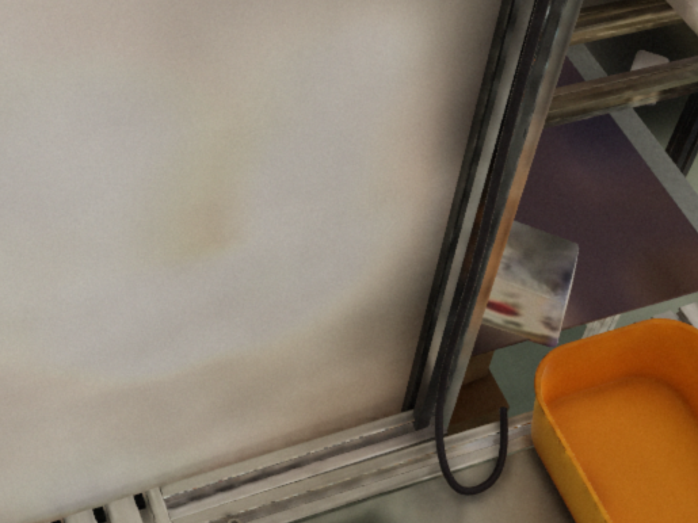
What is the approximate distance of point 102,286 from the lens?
0.62m

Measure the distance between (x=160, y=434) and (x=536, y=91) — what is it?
358 mm

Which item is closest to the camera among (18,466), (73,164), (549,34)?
(73,164)

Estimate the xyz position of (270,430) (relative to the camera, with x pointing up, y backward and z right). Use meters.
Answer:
(-0.128, -0.822, -0.059)

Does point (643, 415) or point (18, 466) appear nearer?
point (18, 466)

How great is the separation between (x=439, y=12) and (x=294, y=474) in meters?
0.40

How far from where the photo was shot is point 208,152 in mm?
569

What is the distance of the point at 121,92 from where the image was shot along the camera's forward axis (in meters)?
0.52

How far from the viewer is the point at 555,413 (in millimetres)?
871

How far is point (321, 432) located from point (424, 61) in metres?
0.37

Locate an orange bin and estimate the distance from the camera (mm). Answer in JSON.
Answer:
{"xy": [667, 399], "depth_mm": 890}

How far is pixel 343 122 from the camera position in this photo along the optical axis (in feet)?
1.95

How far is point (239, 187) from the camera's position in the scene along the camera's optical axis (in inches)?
23.61

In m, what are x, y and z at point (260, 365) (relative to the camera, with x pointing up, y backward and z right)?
(-0.071, -0.747, -0.060)

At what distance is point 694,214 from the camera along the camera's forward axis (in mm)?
1034

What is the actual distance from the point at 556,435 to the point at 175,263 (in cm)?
32.1

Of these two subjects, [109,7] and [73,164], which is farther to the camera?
[73,164]

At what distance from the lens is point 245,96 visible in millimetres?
550
